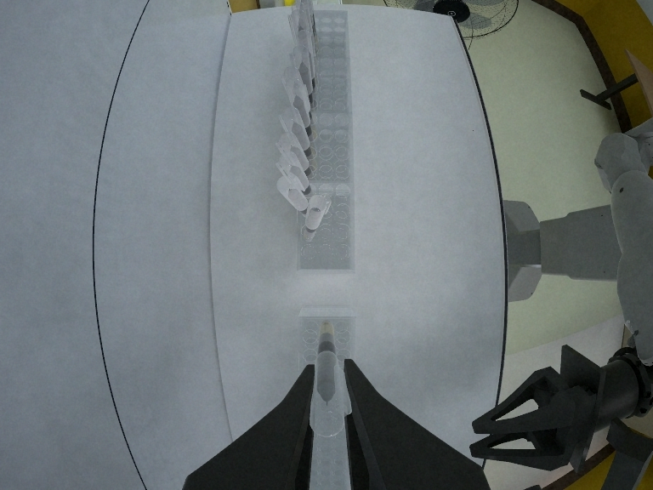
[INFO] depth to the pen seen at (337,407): 73 mm
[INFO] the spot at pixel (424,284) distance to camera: 294 mm
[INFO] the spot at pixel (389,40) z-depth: 310 mm
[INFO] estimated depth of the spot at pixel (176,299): 206 mm
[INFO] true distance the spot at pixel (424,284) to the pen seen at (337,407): 244 mm
